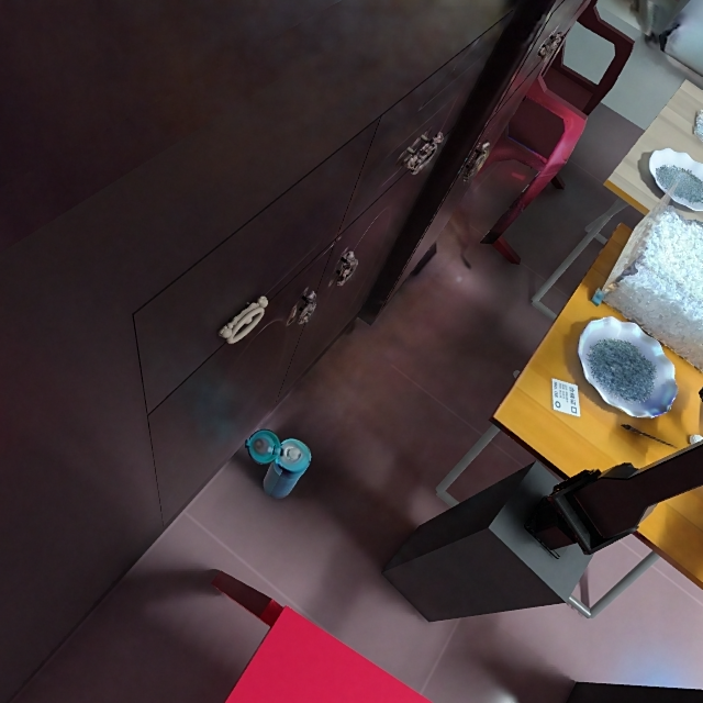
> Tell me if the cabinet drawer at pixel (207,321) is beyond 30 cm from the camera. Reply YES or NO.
YES.
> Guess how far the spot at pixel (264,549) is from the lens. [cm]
Around 116.7 cm.
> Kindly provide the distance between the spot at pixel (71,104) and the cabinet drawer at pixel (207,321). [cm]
Around 32.4 cm.
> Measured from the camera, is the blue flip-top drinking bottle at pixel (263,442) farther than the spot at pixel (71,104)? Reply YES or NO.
YES.
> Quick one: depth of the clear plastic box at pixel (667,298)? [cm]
Around 95.6 cm.
